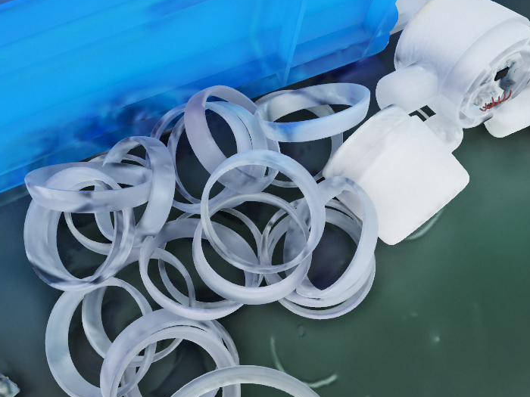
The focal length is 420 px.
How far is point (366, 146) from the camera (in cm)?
20.3
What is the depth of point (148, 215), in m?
0.208
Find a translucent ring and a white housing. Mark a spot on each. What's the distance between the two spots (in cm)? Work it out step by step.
Translucent ring: at (303, 395), depth ≈ 11.3 cm
White housing: at (480, 39), depth ≈ 20.2 cm
Gap across the image ≈ 16.8 cm
Depth gap = 20.2 - 11.3 = 8.9 cm
Distance = sqrt(gap across the image^2 + depth gap^2) = sqrt(16.8^2 + 8.9^2) = 19.0 cm
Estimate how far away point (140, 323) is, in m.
0.193
